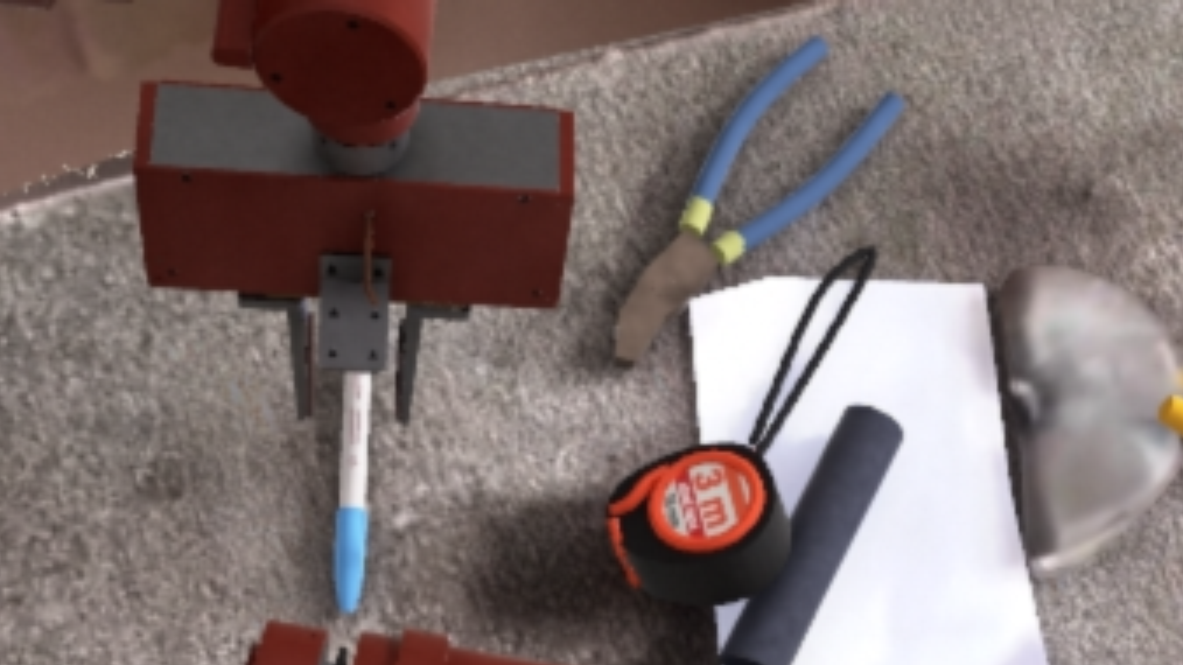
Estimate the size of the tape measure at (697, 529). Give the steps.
Real size ~ 7.7 cm
Edge pixels: (618, 556), (783, 501)
Apparent size = sqrt((783 - 618)**2 + (556 - 501)**2) = 174 px
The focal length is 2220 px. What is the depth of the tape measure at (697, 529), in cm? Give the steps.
Depth = focal length * real size / apparent size = 2220 * 7.7 / 174 = 98.2 cm
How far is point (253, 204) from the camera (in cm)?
83.2
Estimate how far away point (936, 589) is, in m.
1.030
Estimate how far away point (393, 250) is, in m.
0.860
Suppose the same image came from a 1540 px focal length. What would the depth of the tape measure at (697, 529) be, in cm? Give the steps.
Depth = focal length * real size / apparent size = 1540 * 7.7 / 174 = 68.1 cm
